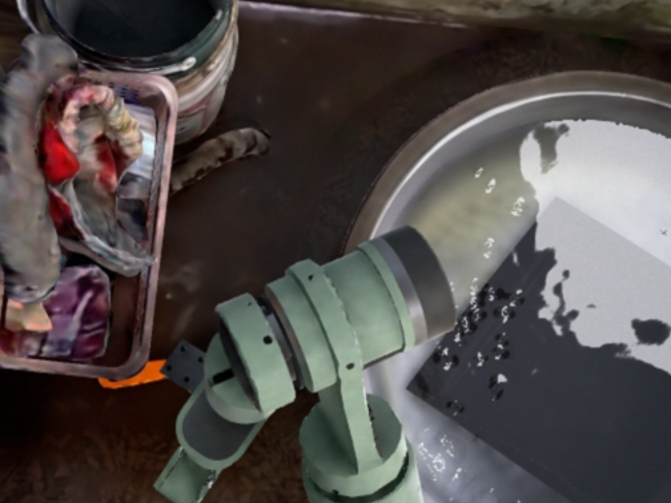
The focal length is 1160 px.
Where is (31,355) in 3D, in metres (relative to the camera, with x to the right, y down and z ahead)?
(-0.257, 0.088, 0.969)

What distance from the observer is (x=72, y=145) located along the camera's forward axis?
2.933ft

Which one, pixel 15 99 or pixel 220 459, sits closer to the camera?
pixel 220 459

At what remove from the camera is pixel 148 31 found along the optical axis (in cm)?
120.9

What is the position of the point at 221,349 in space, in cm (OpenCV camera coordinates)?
(-5.7, 4.9, 58.4)

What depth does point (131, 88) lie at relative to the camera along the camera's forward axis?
1003 mm

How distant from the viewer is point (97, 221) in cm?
94.6

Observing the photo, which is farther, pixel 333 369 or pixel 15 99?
pixel 15 99

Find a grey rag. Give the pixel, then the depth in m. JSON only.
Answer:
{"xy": [7, 204], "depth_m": 0.867}

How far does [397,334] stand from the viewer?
54.4cm

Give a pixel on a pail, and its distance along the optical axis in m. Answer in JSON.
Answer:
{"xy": [208, 71], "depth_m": 1.122}

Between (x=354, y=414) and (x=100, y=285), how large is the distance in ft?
1.48

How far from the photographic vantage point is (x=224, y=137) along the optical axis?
1.29 metres

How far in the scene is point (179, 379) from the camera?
765 mm

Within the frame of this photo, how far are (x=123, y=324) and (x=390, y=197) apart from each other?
0.32m

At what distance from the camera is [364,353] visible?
21.37 inches

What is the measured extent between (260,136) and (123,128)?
393 millimetres

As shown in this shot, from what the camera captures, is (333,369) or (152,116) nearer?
(333,369)

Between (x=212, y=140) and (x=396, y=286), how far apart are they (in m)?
0.79
